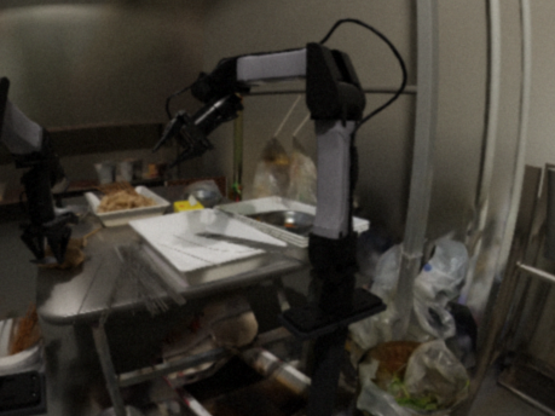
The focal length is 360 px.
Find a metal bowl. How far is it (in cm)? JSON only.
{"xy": [207, 194], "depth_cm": 143.3}
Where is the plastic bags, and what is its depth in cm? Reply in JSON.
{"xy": [271, 183], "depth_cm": 130.3}
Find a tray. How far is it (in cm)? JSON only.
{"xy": [255, 356], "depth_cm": 118.3}
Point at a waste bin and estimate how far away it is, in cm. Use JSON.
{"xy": [411, 364], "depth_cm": 93.2}
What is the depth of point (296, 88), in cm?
117.4
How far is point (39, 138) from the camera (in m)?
0.583
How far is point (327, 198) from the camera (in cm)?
59.3
